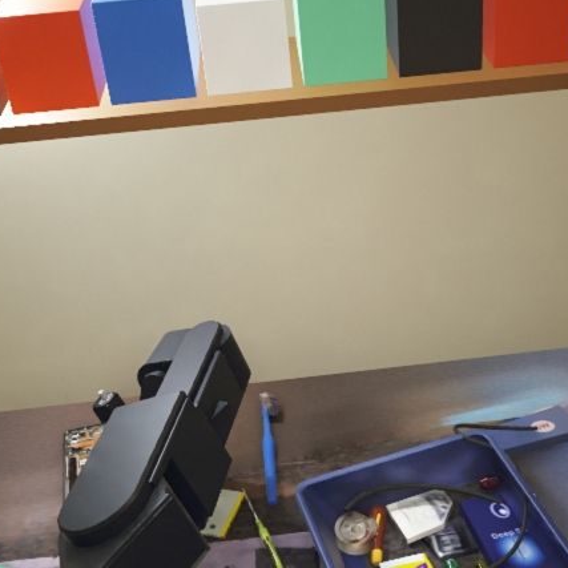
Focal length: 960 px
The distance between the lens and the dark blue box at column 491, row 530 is one hundred ten centimetres.
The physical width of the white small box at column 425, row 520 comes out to seven centimetres.
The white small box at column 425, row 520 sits one hundred twelve centimetres from the camera.
